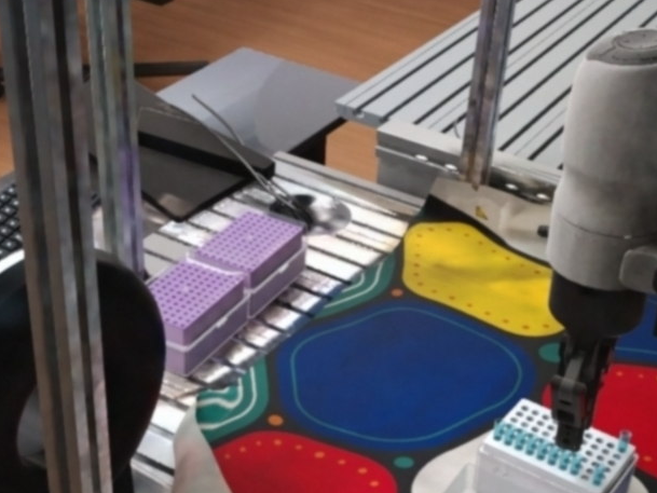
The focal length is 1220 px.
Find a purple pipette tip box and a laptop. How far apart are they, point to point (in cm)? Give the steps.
Purple pipette tip box: at (250, 234), depth ≈ 133.0 cm
Laptop: at (197, 189), depth ≈ 150.2 cm
Gap across the image ≈ 10.5 cm
Depth gap = 150.2 − 133.0 = 17.2 cm
Distance = √(gap across the image² + depth gap²) = √(10.5² + 17.2²) = 20.2 cm
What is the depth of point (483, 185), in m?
1.47
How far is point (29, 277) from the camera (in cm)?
71.8
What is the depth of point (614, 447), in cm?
107.2
